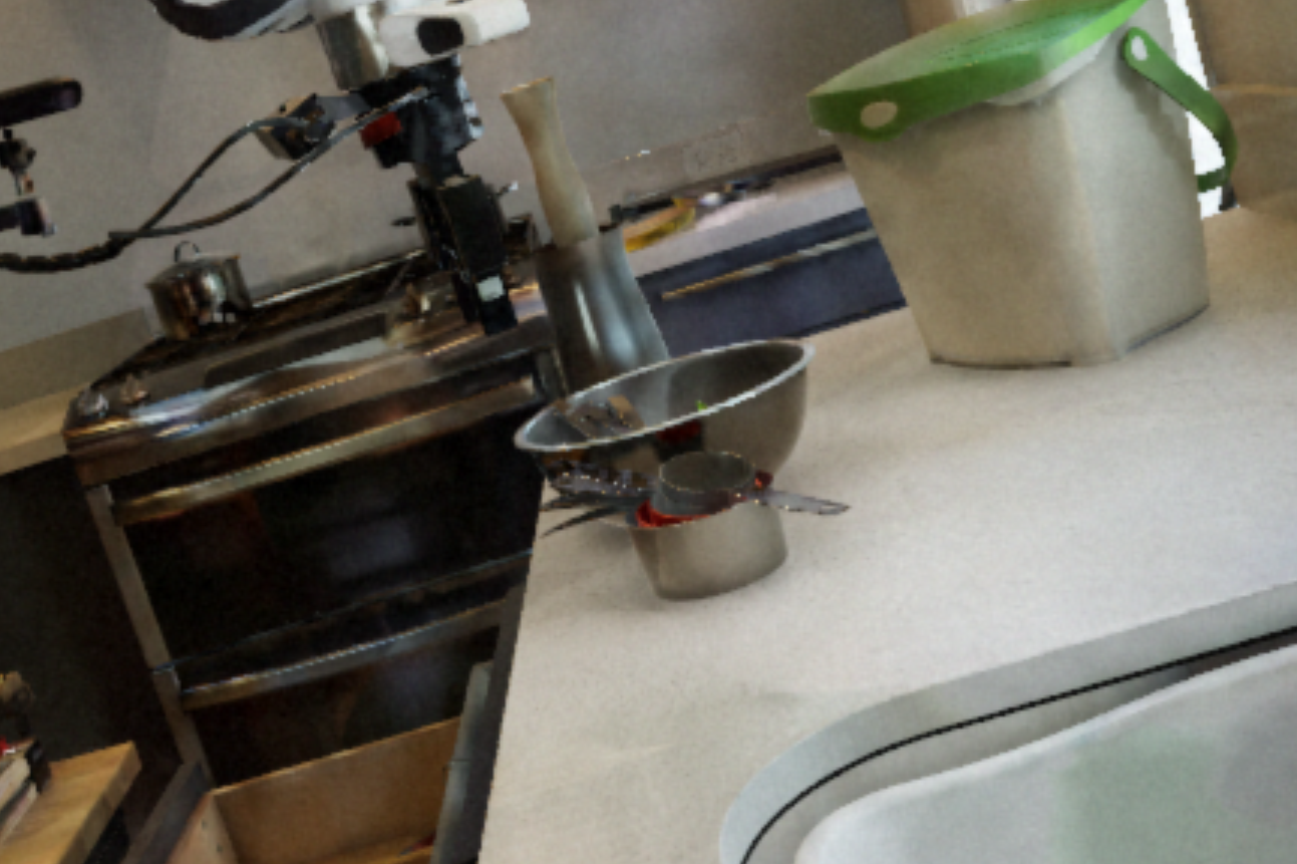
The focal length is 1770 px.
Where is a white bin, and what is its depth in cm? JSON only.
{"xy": [979, 188], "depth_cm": 116.7}
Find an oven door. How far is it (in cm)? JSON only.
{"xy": [260, 555], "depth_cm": 265.0}
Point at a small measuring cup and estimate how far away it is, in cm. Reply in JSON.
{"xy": [732, 483], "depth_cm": 98.9}
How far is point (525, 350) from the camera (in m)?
2.629
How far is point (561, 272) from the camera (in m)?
1.367
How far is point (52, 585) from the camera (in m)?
2.718
